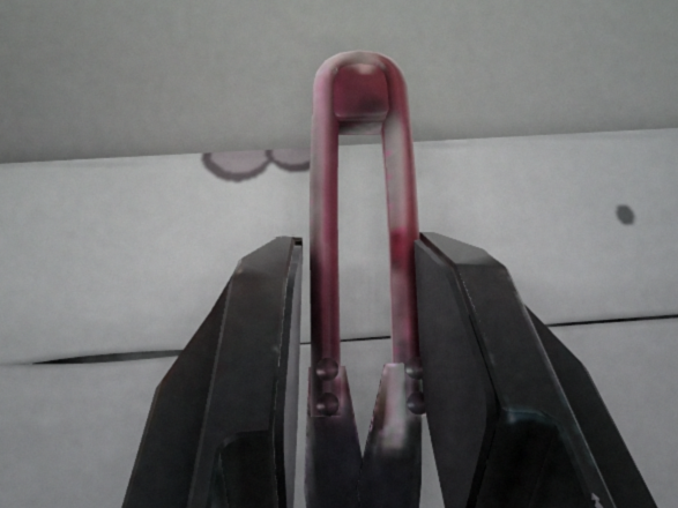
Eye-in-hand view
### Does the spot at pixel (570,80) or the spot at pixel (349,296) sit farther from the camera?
the spot at pixel (570,80)

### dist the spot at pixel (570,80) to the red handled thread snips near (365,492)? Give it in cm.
12 cm

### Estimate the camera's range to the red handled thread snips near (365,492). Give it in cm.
9 cm

